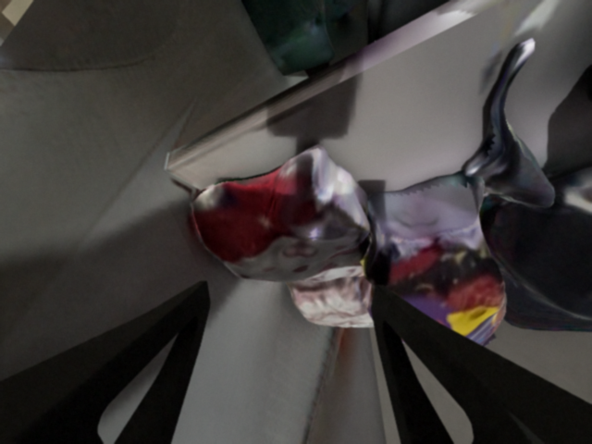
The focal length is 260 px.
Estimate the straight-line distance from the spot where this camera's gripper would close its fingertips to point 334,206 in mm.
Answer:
68

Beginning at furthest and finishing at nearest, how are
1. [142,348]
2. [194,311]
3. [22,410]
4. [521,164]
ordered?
[521,164] → [194,311] → [142,348] → [22,410]

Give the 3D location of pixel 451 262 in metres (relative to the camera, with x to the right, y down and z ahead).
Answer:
(0.103, 0.027, 0.171)

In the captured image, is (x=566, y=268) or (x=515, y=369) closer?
(x=515, y=369)

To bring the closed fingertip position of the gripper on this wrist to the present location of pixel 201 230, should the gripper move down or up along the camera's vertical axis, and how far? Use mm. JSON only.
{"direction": "up", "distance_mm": 25}

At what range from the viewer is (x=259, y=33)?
0.37 meters

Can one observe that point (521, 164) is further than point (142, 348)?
Yes

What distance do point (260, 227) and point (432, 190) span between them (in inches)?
5.01

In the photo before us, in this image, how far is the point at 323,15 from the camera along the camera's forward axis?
0.34 m

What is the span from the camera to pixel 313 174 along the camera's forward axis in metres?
0.15

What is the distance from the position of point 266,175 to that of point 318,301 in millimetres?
131

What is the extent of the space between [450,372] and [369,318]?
19.3cm

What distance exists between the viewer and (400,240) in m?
0.19

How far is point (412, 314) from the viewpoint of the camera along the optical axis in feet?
0.27

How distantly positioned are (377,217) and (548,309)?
22.9cm

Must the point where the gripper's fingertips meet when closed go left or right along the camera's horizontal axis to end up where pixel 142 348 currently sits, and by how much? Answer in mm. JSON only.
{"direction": "left", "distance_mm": 37}

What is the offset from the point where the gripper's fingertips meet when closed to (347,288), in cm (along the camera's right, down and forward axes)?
(4.8, 2.8, 11.9)

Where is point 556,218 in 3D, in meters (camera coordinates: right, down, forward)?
(0.190, -0.002, 0.188)

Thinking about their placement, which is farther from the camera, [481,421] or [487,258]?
[487,258]

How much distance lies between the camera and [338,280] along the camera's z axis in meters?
0.24

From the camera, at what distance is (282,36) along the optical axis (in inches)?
14.55

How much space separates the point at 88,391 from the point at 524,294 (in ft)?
1.22

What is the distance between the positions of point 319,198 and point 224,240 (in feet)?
0.24

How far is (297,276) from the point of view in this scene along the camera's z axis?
19.1cm

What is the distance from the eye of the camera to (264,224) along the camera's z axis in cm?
16.3

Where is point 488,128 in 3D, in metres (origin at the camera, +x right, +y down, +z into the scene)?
(0.109, -0.053, 0.145)

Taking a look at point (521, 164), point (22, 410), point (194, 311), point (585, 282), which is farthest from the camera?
point (585, 282)
